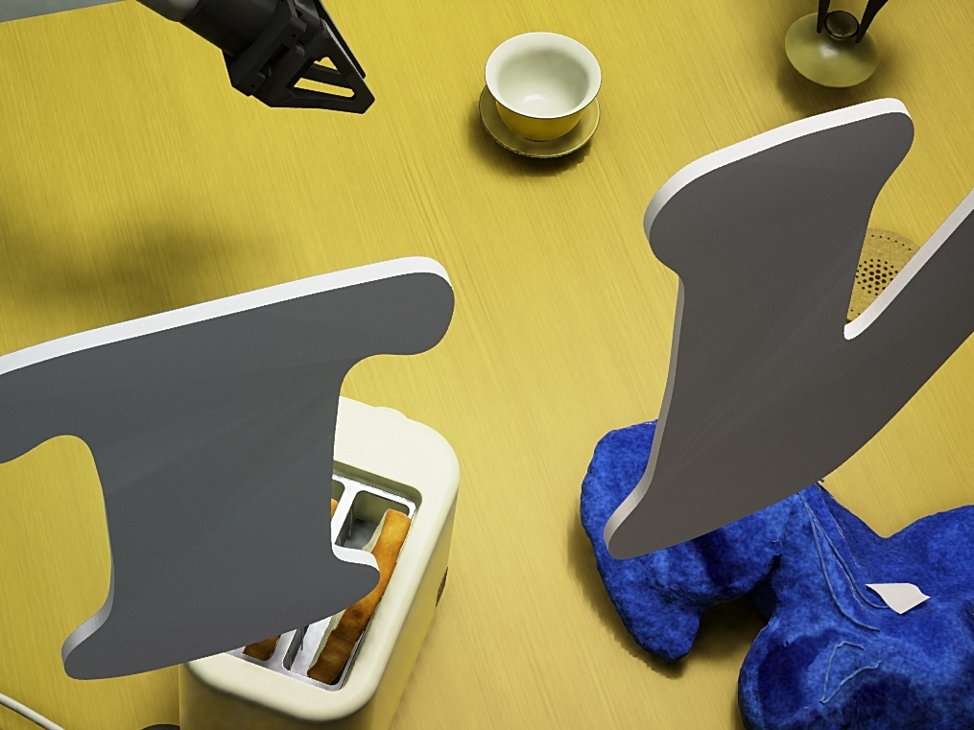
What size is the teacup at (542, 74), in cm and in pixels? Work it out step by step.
Real span ≈ 8.7 cm
Opposite edges: (524, 33), (568, 131)
Span in the image = √((568 − 524)² + (131 − 33)²) = 107 px
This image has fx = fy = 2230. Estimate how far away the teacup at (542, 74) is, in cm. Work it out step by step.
Distance = focal length × real span ÷ span in the image = 2230 × 8.7 ÷ 107 = 181.3 cm
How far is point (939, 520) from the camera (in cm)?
157.7
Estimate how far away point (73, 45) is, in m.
1.80
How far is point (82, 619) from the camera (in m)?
1.53
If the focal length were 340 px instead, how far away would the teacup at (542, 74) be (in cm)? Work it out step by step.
Distance = focal length × real span ÷ span in the image = 340 × 8.7 ÷ 107 = 27.6 cm
